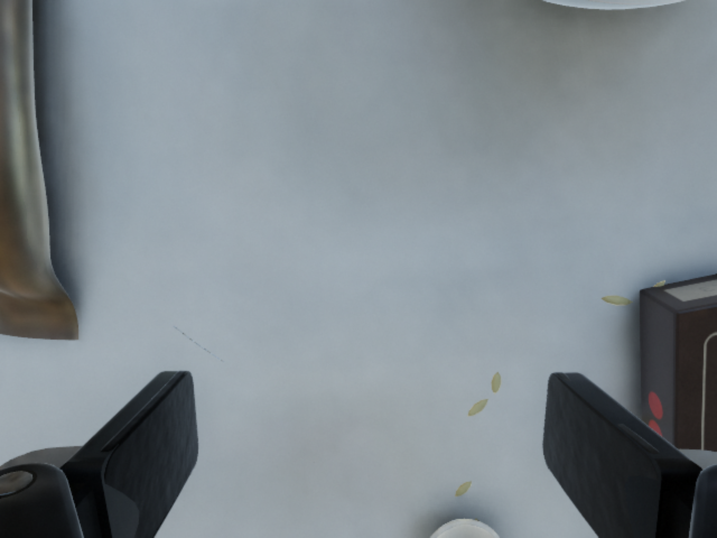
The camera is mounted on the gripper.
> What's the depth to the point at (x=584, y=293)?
around 15.4 cm
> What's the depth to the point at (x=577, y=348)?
around 16.0 cm
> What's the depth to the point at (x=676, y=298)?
around 14.2 cm
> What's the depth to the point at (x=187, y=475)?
around 10.0 cm
